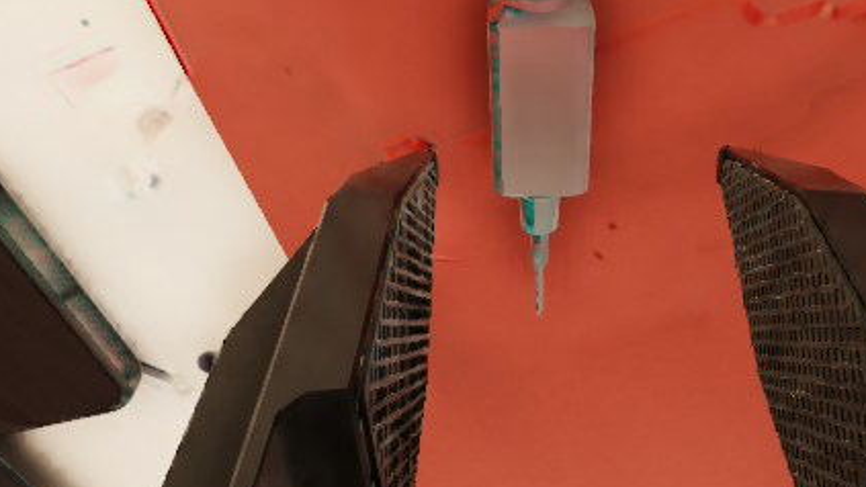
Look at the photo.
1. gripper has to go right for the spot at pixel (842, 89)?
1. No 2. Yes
2. Yes
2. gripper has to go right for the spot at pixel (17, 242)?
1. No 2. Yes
1. No
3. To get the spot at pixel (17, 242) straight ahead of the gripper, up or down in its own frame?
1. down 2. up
1. down
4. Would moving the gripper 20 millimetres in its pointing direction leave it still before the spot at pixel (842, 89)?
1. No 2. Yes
2. Yes
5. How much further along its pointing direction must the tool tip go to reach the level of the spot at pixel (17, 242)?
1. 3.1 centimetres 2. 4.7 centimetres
1. 3.1 centimetres
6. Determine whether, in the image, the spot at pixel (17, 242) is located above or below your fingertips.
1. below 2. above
1. below
